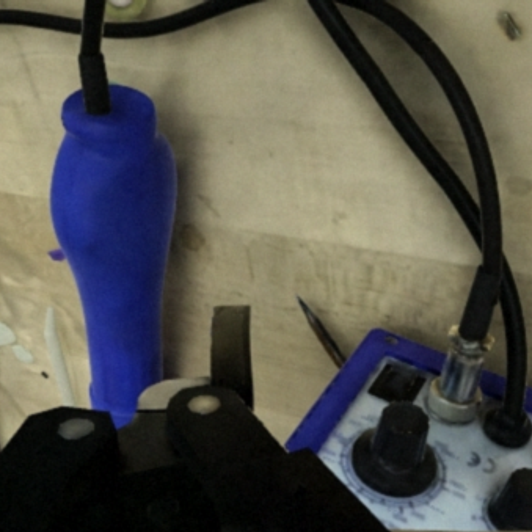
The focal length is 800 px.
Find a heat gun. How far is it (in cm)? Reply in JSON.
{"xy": [115, 154], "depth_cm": 27.3}
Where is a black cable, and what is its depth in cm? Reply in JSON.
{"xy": [429, 149], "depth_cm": 25.0}
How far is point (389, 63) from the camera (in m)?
0.250
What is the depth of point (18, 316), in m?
0.433
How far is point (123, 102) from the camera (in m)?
0.277
